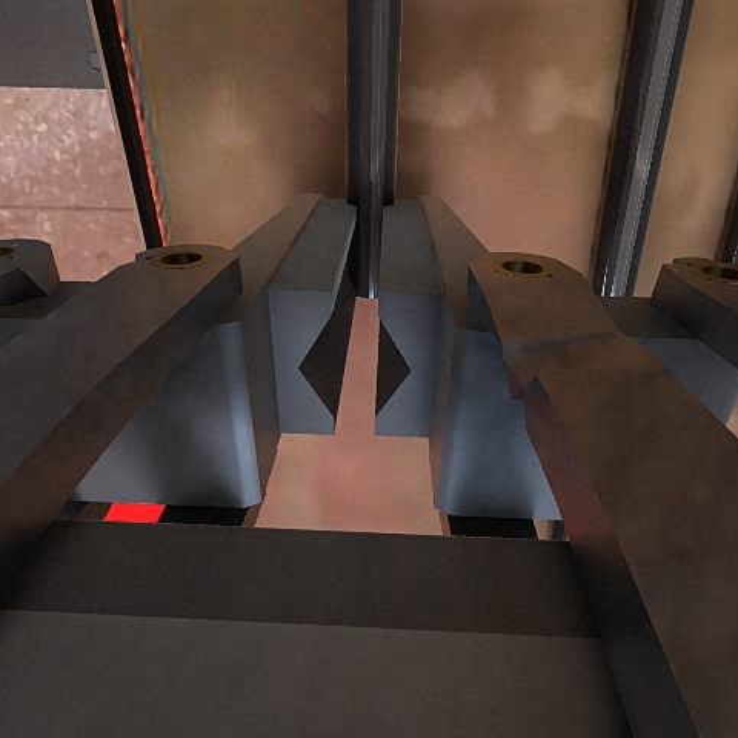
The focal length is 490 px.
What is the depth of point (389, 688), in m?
0.018
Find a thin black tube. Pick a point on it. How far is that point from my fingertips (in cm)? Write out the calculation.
Where the fingertips would meet: at (369, 250), depth ≈ 10.9 cm
Thin black tube: at (617, 266), depth ≈ 11.7 cm
Forward = object depth - fingertip depth = 11.7 - 10.9 = 0.8 cm
Right of the fingertips ≈ 5.9 cm
Down from the fingertips ≈ 0.2 cm
Straight-line distance = sqrt(forward^2 + right^2 + down^2) = sqrt(0.8^2 + 5.9^2 + 0.2^2) = 6.0 cm
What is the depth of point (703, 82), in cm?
10.4
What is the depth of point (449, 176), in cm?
11.6
